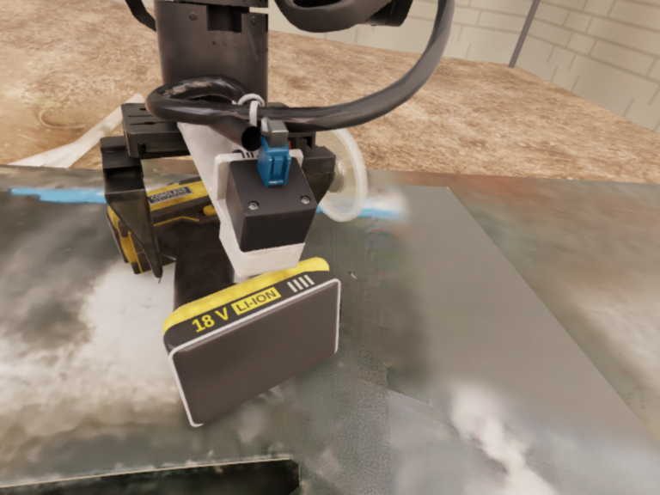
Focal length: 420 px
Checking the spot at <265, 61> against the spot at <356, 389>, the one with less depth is the spot at <265, 61>.
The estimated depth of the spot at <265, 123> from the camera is 15.5 cm.
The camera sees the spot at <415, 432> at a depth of 25.5 cm.
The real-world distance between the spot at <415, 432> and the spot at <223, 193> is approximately 18.0 cm.
